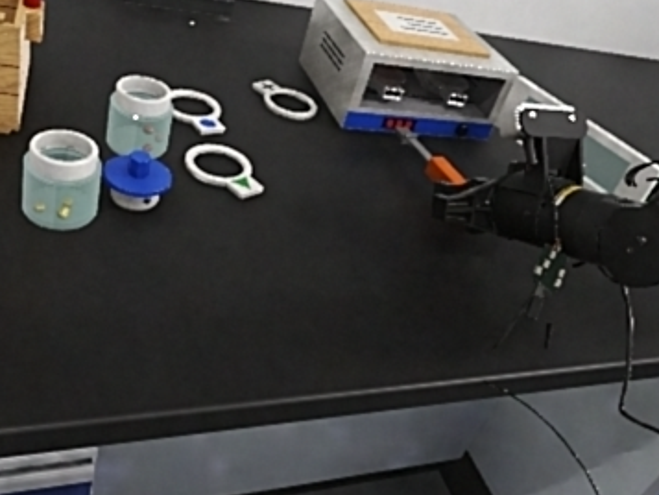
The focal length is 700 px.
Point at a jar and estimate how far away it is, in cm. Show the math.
Location: (52, 202)
Opposite edges: (57, 228), (65, 131)
Size in pixels = √((65 − 57)² + (228 − 131)²) = 97 px
Actual size ≈ 7.4 cm
Distance from the camera = focal length × actual size / size in pixels = 700 × 7.4 / 97 = 53.4 cm
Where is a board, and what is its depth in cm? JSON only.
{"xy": [421, 34], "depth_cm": 80.2}
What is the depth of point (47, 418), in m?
0.398
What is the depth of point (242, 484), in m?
1.152
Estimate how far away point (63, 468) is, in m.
0.481
